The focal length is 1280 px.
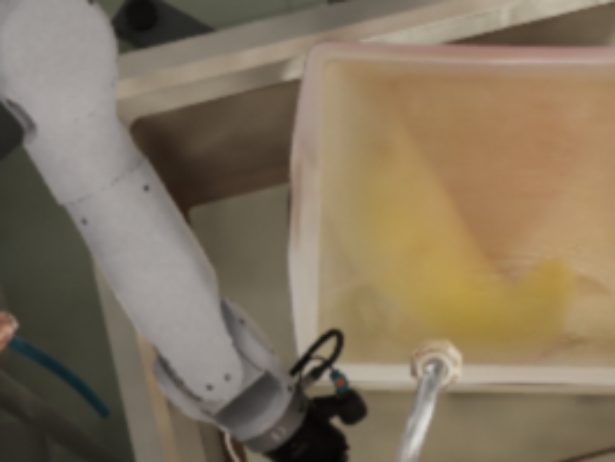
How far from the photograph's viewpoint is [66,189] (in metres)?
1.102

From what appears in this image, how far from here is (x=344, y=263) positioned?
1387 mm

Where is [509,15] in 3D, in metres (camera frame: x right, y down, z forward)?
(0.236, -0.251, 1.514)

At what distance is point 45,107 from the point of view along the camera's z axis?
1.065m

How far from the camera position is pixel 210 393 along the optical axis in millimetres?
1139

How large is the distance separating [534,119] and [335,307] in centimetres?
30.7

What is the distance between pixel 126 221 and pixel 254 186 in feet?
2.063

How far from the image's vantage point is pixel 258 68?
59.45 inches

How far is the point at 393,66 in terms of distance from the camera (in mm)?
1440

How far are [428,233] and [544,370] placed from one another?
201 millimetres

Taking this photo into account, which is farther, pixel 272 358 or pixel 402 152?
pixel 402 152

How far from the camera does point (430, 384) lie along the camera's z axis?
108.9 centimetres

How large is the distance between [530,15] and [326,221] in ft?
1.186

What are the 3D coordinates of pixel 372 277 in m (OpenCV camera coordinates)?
(0.071, 0.050, 1.389)

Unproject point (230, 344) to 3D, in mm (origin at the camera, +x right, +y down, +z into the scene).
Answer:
(-67, 100, 1134)

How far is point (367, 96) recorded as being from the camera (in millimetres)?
1444

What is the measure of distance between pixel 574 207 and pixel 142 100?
507 mm

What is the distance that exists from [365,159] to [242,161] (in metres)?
0.296

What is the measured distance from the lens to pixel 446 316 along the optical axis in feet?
4.481

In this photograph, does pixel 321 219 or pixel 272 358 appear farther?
pixel 321 219
